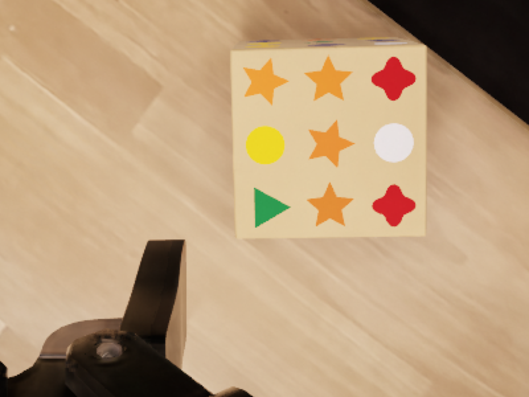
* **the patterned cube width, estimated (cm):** 6
